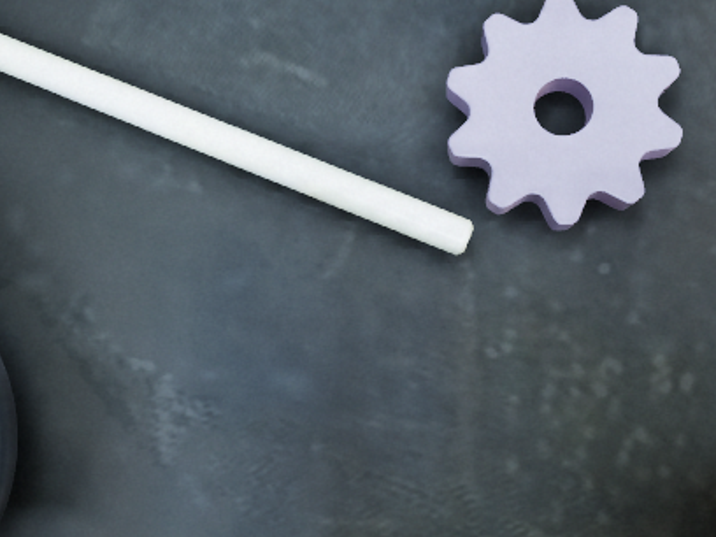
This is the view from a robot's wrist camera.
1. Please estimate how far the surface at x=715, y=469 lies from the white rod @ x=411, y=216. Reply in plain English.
approx 3.6 inches
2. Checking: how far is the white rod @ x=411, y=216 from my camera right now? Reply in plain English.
I'd say 6.3 inches.
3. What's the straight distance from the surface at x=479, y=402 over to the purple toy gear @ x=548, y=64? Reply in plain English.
Estimated: 3.1 inches.
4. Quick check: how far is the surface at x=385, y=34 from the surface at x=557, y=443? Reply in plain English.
4.2 inches or so.
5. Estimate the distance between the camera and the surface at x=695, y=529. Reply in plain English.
It's about 6.1 inches away.
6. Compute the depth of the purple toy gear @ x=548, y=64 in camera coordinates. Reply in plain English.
Approximately 6.3 inches.
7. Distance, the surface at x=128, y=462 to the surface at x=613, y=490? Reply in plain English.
I get 4.6 inches.
